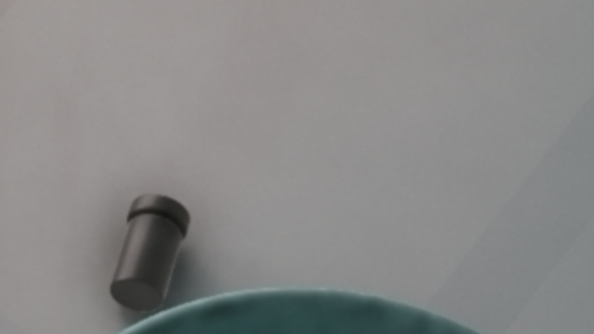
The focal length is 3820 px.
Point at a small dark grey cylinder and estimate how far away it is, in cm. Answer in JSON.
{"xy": [160, 218], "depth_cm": 54.6}
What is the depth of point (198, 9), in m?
0.58
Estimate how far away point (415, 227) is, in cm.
56.0
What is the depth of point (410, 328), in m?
0.44
